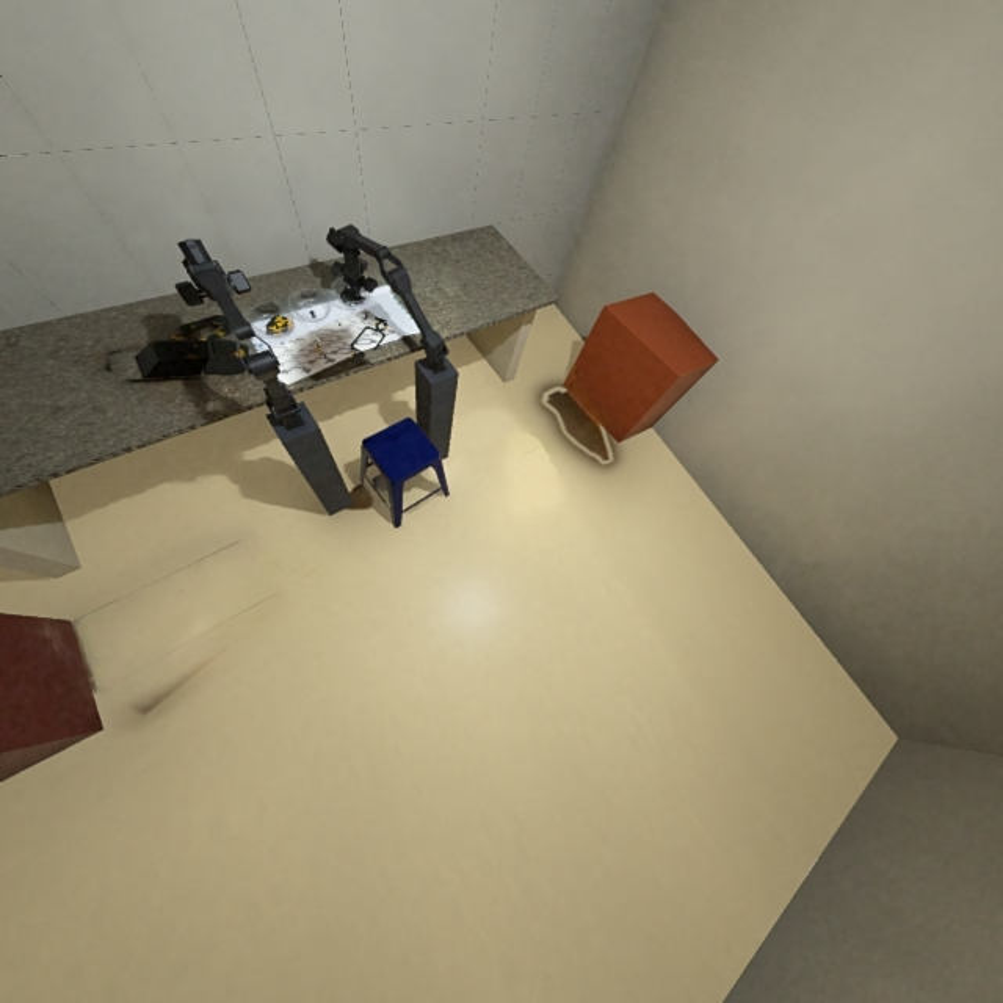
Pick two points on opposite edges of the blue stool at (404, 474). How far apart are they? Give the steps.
True span ≈ 43.5 cm
Edge pixels: (377, 431), (421, 501)
Span in pixels = sqrt((421 - 377)^2 + (501 - 431)^2) = 83 px
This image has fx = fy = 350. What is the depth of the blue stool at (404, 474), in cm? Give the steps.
Depth = focal length * true span / span in pixels = 350 * 43.5 / 83 = 183.4 cm
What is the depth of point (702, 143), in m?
1.723
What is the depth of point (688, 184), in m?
1.840
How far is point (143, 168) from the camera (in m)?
1.128
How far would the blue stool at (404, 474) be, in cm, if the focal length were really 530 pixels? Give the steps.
Depth = focal length * true span / span in pixels = 530 * 43.5 / 83 = 277.8 cm
